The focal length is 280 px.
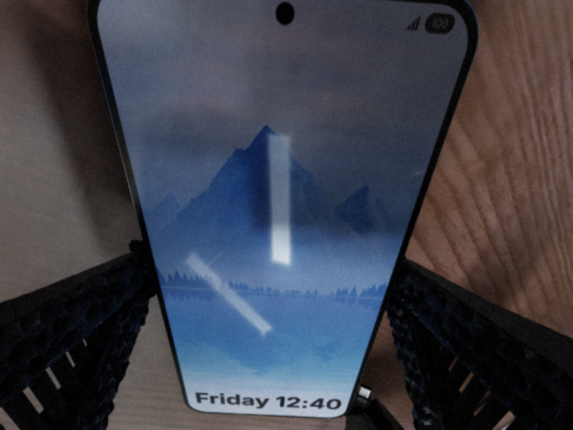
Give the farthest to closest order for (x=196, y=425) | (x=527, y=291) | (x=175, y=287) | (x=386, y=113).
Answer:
(x=527, y=291) → (x=196, y=425) → (x=175, y=287) → (x=386, y=113)

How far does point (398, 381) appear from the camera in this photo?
249 millimetres

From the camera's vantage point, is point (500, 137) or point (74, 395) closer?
point (74, 395)

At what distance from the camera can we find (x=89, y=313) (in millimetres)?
64

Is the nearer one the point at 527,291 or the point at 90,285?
the point at 90,285

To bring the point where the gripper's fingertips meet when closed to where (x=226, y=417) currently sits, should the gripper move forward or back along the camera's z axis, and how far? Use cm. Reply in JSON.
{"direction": "forward", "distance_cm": 8.9}

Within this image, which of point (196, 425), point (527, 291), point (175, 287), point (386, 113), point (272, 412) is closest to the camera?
point (386, 113)

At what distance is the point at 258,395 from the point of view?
12.0 cm

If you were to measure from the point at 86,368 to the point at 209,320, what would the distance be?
0.04 m

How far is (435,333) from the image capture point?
66mm

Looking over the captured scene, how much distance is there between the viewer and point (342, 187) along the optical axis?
0.227 feet

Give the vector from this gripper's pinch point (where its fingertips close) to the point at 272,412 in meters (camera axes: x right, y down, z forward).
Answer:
(-0.002, 0.072, 0.034)

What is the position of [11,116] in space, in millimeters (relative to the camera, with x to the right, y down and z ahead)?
(-72, -26, 73)

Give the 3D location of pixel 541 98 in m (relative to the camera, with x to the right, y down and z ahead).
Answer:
(0.122, -0.056, 0.134)

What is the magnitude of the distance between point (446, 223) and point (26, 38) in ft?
0.60

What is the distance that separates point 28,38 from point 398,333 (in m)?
0.13

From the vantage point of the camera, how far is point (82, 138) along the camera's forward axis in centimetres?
8.1

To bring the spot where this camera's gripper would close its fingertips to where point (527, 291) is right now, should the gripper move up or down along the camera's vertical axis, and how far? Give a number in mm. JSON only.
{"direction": "down", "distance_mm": 49}

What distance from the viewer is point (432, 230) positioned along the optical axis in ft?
0.52

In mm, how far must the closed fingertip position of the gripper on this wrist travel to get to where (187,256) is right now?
28

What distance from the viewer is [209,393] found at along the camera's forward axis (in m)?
0.12

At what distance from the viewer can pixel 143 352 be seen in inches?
5.11

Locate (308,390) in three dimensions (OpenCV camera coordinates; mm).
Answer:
(9, 74, 118)

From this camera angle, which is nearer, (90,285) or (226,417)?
(90,285)

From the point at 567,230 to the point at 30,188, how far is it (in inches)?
12.50

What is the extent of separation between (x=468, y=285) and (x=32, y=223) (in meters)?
0.25

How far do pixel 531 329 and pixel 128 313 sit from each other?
0.09 meters
